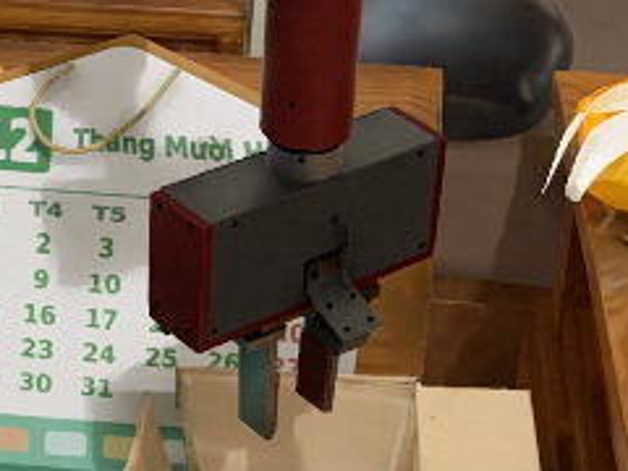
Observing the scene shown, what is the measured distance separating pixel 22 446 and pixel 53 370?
0.174 ft

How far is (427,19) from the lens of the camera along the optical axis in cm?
157.0

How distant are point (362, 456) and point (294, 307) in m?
0.26

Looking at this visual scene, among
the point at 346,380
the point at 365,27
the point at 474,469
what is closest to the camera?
the point at 474,469

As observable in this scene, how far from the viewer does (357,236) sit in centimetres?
101.6

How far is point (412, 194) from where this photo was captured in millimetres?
1030

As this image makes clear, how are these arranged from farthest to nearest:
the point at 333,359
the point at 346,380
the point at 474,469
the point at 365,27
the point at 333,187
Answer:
the point at 365,27 → the point at 346,380 → the point at 474,469 → the point at 333,359 → the point at 333,187

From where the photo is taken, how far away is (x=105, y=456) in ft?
4.17

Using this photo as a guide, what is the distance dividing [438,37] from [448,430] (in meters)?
0.48

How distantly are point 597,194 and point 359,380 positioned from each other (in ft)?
0.70

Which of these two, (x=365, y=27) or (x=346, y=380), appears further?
(x=365, y=27)

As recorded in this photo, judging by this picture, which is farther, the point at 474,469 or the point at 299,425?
the point at 299,425

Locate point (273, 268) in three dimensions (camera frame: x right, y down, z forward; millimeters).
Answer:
(-20, 16, 983)

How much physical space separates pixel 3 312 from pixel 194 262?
35.8cm

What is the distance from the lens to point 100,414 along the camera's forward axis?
1.27 metres

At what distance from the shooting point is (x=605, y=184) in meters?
1.27

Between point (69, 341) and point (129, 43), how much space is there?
0.20 meters

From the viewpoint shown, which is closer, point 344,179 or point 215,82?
point 344,179

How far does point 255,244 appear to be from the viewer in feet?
3.17

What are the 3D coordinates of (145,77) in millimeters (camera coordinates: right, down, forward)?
(-109, -102, 1284)

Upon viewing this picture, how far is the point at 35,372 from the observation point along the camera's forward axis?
50.18 inches

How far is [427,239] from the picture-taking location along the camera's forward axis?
1.06 meters

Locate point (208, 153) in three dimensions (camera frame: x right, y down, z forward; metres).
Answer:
(-0.068, -0.053, 1.281)
